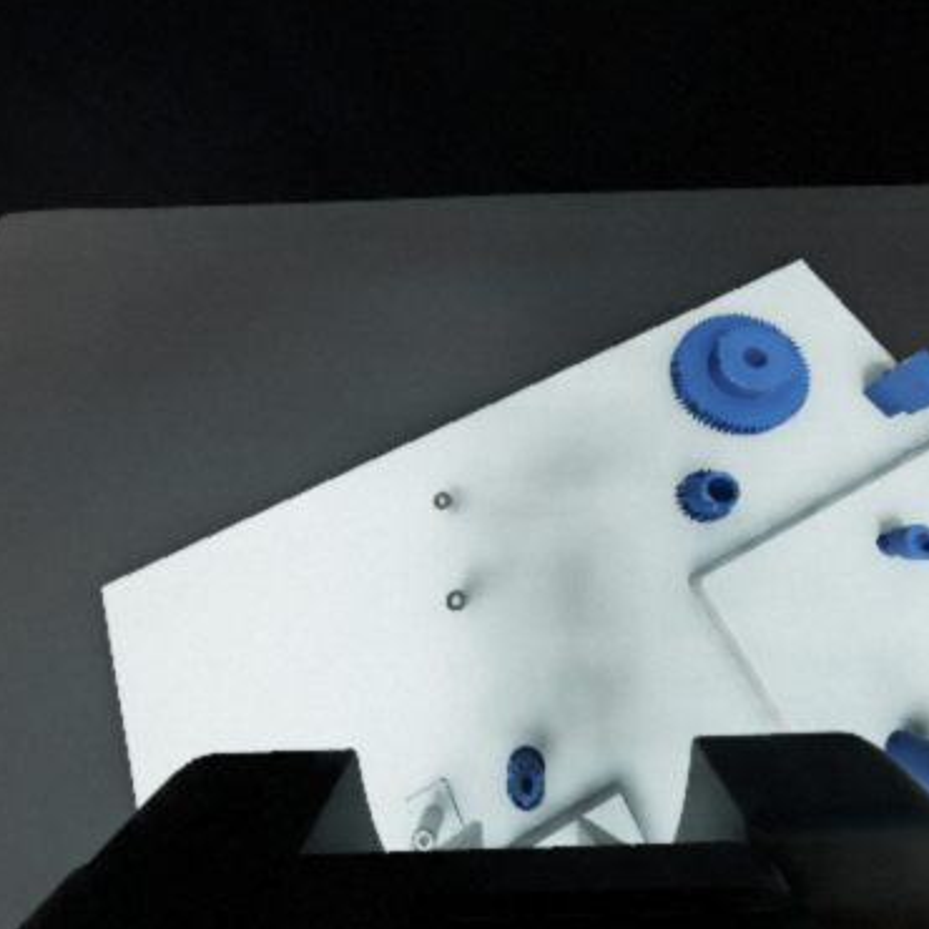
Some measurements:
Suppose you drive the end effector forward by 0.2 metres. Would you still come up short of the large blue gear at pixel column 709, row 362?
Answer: no
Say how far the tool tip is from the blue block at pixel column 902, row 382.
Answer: 0.228 metres.
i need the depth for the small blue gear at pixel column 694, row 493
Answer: The depth is 0.165 metres.
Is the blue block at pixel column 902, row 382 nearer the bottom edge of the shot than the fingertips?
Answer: No.
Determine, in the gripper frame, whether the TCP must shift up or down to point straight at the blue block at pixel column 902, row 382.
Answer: It's up in the gripper's frame.
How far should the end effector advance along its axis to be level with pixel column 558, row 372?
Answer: Pixel column 558, row 372: 0.101 metres.
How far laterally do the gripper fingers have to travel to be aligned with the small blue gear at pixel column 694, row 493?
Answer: About 0.071 metres to the right.
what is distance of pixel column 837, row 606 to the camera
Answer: Looks like 0.150 metres.
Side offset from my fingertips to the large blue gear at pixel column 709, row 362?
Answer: About 0.088 metres to the right, I think.
